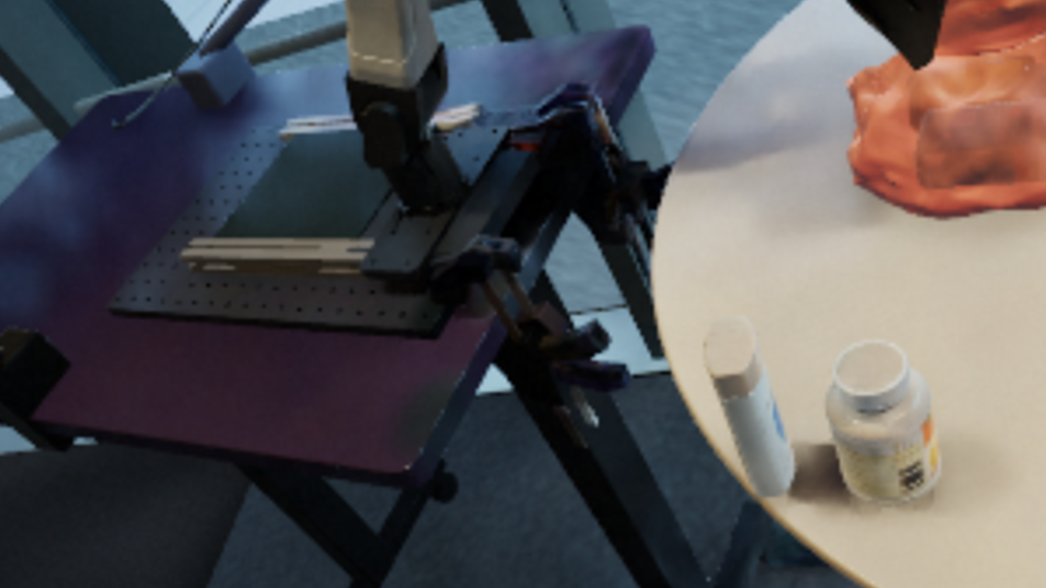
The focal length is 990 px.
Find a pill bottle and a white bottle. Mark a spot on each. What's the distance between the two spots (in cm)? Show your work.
Pill bottle: at (879, 460), depth ≈ 54.6 cm
White bottle: at (750, 428), depth ≈ 56.5 cm
Offset in the image plane ≈ 7.0 cm
Depth offset = 56.5 - 54.6 = 1.9 cm
Distance = √(offset in the image plane² + depth offset²) = √(7.0² + 1.9²) = 7.3 cm
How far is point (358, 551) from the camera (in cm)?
192.2
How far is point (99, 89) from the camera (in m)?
2.039
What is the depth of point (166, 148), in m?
1.321
